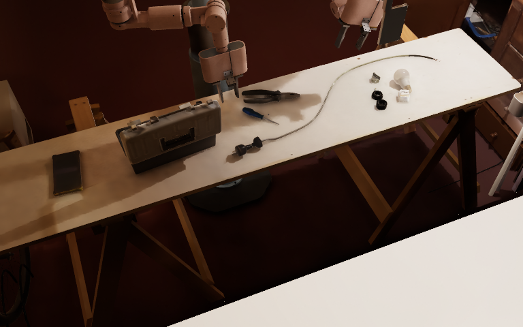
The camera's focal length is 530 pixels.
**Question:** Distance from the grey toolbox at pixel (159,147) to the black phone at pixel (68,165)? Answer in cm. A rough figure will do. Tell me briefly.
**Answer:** About 36cm, straight-line.

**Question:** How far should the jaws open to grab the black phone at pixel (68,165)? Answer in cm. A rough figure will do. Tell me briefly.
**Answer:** About 9cm across.

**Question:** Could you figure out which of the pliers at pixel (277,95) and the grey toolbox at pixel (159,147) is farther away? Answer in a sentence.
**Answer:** The pliers are deeper.

